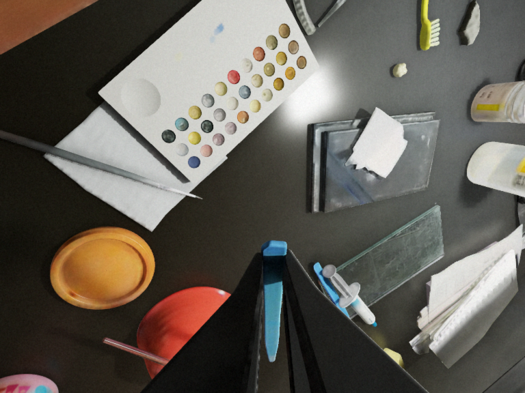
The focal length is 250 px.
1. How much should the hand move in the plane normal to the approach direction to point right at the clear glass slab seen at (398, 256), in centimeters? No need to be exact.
It's 18 centimeters to the right and 17 centimeters down in the gripper's frame.
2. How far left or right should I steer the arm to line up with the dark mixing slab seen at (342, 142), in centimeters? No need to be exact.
7 centimeters to the right, approximately.
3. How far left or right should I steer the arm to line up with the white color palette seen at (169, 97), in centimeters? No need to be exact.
8 centimeters to the left, approximately.
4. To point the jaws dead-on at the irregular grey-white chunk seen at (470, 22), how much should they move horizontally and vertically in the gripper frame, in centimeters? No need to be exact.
To center the irregular grey-white chunk seen at (470, 22) on the tool axis, the gripper moves 20 centimeters to the right and 11 centimeters up.
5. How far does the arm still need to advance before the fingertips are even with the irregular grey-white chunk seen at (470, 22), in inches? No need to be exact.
9 inches more.
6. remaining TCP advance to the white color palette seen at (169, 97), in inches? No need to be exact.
5 inches along the approach axis.
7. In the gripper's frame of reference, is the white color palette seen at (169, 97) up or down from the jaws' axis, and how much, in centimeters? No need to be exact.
Go 5 centimeters up.
